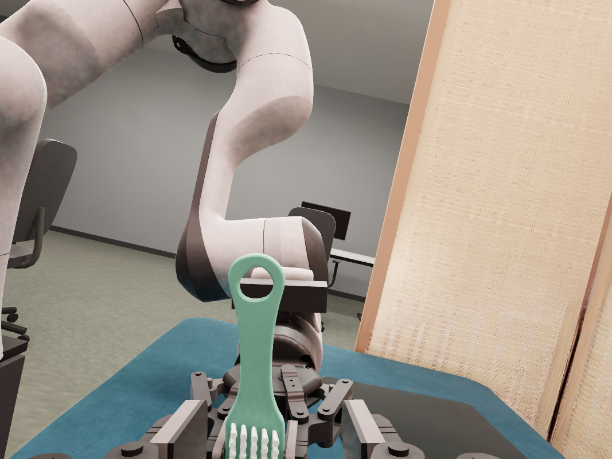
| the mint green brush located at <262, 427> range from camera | 23.0 cm |
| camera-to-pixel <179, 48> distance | 62.8 cm |
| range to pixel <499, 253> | 93.4 cm |
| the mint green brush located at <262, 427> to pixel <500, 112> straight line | 93.3 cm |
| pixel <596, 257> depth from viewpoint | 93.2 cm |
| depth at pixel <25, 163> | 47.2 cm |
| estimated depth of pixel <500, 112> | 93.1 cm |
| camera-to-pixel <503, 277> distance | 93.4 cm |
